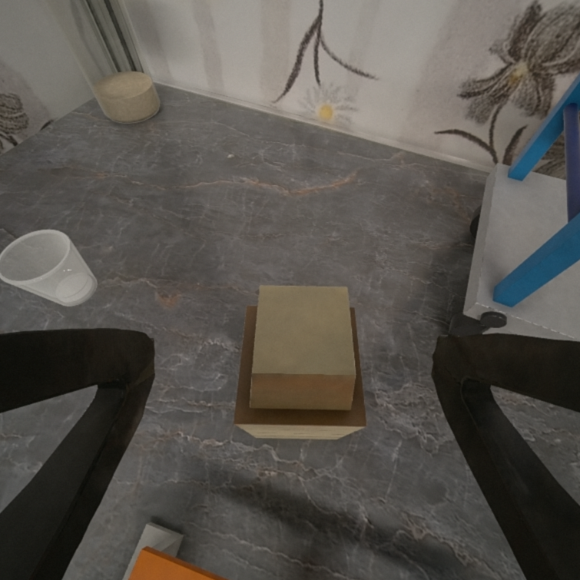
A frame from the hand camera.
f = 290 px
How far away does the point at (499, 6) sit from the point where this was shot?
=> approx. 9.8 in
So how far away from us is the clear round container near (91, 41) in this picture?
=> approx. 11.1 in
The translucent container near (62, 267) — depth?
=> approx. 7.5 in
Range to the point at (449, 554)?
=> approx. 5.8 in
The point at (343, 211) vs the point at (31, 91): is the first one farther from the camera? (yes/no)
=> no
